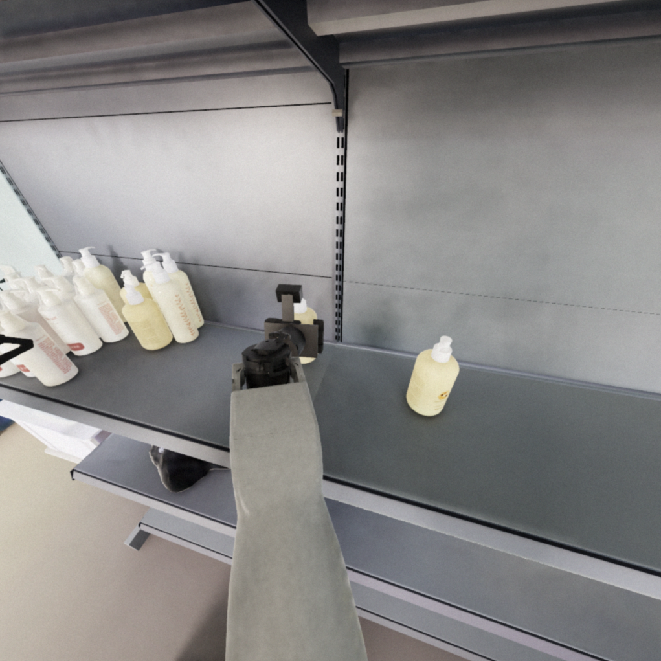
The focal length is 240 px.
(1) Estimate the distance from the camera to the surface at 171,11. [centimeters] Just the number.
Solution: 24.9
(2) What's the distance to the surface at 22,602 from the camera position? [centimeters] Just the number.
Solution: 104.0
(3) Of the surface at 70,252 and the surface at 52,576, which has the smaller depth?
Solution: surface at 70,252
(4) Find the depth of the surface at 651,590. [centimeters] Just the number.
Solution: 29.5
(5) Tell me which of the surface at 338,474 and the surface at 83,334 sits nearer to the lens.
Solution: surface at 338,474
